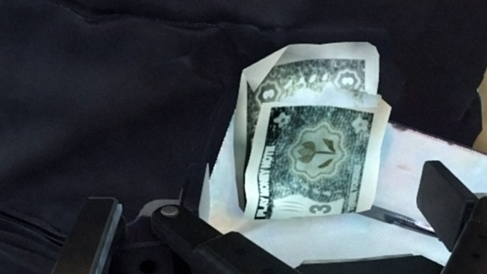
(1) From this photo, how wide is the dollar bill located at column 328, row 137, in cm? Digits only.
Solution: 7.5
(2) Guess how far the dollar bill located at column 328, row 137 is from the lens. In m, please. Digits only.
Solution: 0.192
